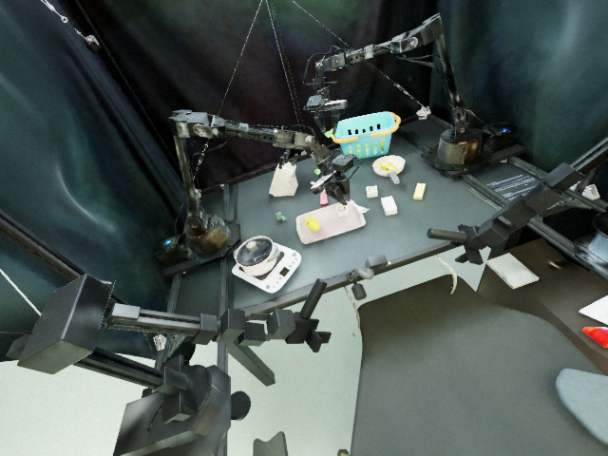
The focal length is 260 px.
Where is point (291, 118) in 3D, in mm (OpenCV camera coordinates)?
(-57, -492, 1152)

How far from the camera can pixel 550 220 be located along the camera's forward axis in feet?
2.887

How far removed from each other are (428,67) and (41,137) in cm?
136.0

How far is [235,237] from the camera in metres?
0.912

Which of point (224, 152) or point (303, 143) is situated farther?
point (224, 152)

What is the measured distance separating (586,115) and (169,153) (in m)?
1.377

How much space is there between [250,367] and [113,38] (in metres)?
1.326

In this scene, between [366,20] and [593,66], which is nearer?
[593,66]

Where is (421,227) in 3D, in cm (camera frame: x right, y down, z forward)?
(35.3, -0.1, 77.4)

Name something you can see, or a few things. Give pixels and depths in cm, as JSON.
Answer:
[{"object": "white pot", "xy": [261, 270], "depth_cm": 73.6}, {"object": "white induction cooker", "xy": [287, 268], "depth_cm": 75.4}, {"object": "white knife block", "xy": [279, 181], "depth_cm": 103.0}, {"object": "pot lid", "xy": [254, 251], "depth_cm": 74.0}, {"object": "teal basket", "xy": [351, 123], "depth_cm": 117.0}]

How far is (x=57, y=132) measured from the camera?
63.0cm

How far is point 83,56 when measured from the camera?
2.551 feet

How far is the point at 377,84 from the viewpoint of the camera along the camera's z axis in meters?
1.142

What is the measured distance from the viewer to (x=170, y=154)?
1.124 m

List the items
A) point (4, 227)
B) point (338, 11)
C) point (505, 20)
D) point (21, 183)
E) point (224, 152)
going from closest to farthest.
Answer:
point (4, 227), point (21, 183), point (505, 20), point (338, 11), point (224, 152)

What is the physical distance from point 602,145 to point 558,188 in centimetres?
8.0

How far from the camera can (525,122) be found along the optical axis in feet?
2.875

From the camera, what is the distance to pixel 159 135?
1.066 m
